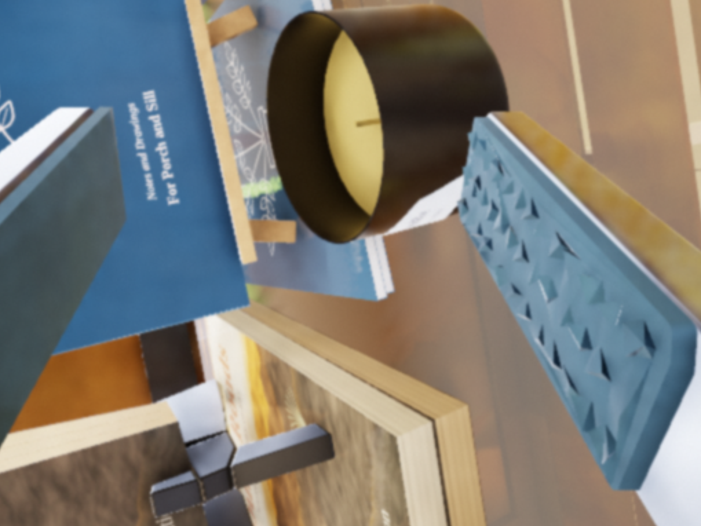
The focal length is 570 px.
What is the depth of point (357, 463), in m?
0.20
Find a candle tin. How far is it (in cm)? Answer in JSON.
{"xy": [364, 95], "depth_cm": 17.3}
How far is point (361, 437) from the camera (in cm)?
19.6
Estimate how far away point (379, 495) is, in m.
0.19
